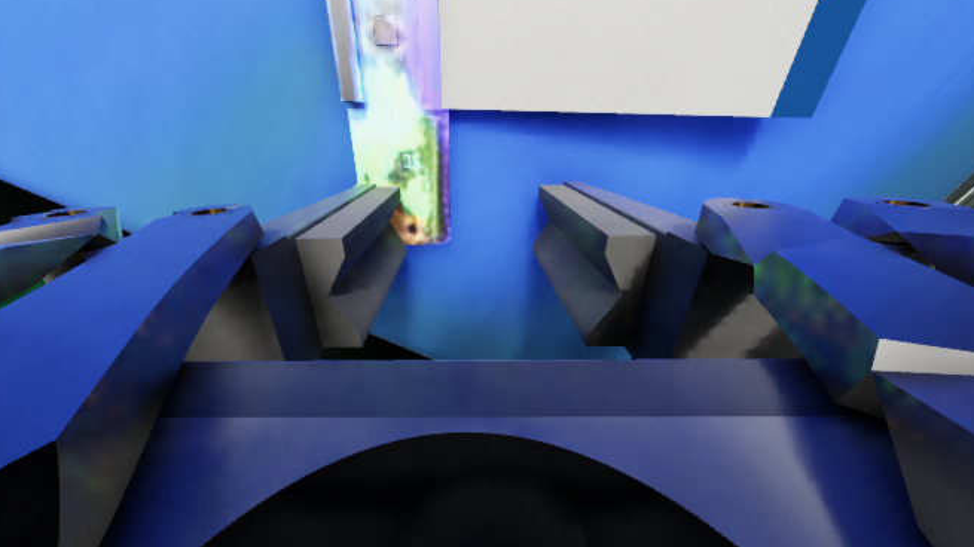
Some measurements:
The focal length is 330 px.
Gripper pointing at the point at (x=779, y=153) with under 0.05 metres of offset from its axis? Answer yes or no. No.
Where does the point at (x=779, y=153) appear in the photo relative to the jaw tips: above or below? Above.
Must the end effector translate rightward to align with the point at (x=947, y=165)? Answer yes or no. Yes.
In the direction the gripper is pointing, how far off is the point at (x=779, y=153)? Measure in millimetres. 7 millimetres.
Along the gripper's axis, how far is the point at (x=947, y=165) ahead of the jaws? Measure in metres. 0.008 metres.
